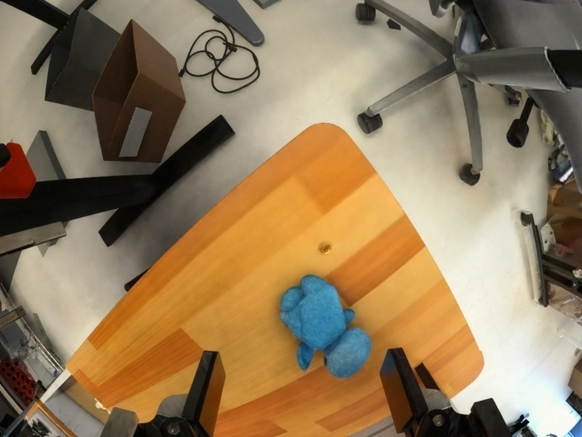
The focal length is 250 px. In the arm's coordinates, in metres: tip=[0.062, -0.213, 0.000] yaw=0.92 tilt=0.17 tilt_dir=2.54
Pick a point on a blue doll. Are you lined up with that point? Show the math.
Blue doll: pixel (320, 305)
Going straight down, the gripper lands at: (301, 319)
Error right in the image ≈ 0.011 m
Error up in the image ≈ 0.010 m
Image right, in the arm's axes = (cos(yaw), sin(yaw)) = (cos(0.92), sin(0.92)) = (0.606, 0.796)
Image up, in the arm's axes = (-sin(yaw), cos(yaw)) = (-0.796, 0.606)
Move = error right × image right + error up × image up = 0.011 × (0.606, 0.796) + 0.010 × (-0.796, 0.606) = (-0.001, 0.015) m
New position = tip + move = (0.062, -0.213) + (-0.001, 0.015) = (0.061, -0.198) m
Length of the move = √((-0.001)² + 0.015²) = 0.015 m
Lined up (within 0.02 m)? 0.015 < 0.02, so yes
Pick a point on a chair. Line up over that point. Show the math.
Chair: pixel (514, 50)
Going straight down, the gripper lands at: (301, 319)
Error right in the image ≈ 0.268 m
Error up in the image ≈ 0.261 m
Image right, in the arm's axes = (cos(yaw), sin(yaw)) = (cos(0.92), sin(0.92)) = (0.606, 0.796)
Image up, in the arm's axes = (-sin(yaw), cos(yaw)) = (-0.796, 0.606)
Move = error right × image right + error up × image up = 0.268 × (0.606, 0.796) + 0.261 × (-0.796, 0.606) = (-0.045, 0.371) m
New position = tip + move = (0.062, -0.213) + (-0.045, 0.371) = (0.017, 0.158) m
Length of the move = √((-0.045)² + 0.371²) = 0.374 m
Already lined up (within 0.02 m)? 0.374 ≥ 0.02, so no
